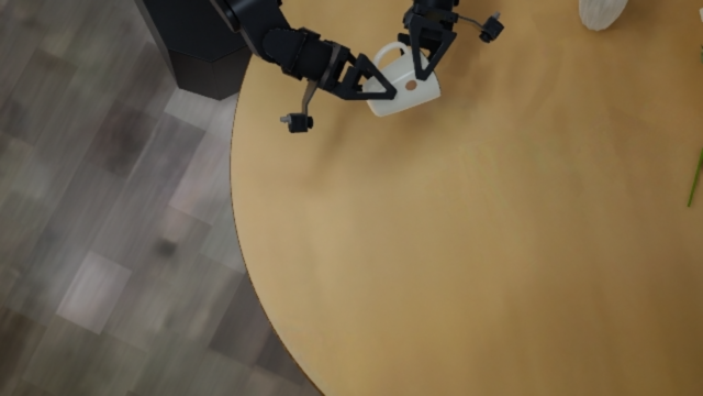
point [421, 84] / point [180, 15] distance (m): 0.89
the white mug @ [410, 97] distance to camera (m): 2.22
point [401, 39] vs point [227, 59] closest: point [401, 39]
point [266, 17] vs point [180, 15] farther: point [180, 15]
far object point [421, 84] vs point [190, 37]: point [190, 37]
the white mug @ [410, 97] → point [194, 48] length (m): 0.85
point [194, 48] z-depth (m): 2.96
